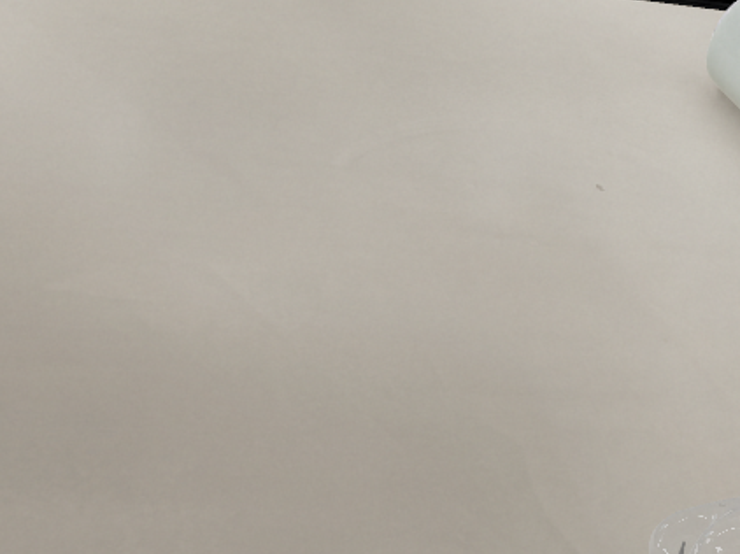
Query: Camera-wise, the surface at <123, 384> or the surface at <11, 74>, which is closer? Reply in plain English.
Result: Of the surface at <123, 384> and the surface at <11, 74>, the lower depth value goes to the surface at <123, 384>.
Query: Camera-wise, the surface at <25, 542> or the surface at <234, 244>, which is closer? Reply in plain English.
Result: Of the surface at <25, 542> and the surface at <234, 244>, the lower depth value goes to the surface at <25, 542>.
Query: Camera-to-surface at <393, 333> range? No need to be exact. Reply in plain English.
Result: The distance between the lens and the surface at <393, 333> is 41cm.
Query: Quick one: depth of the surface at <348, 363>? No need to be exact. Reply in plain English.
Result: The camera is separated from the surface at <348, 363> by 40cm.
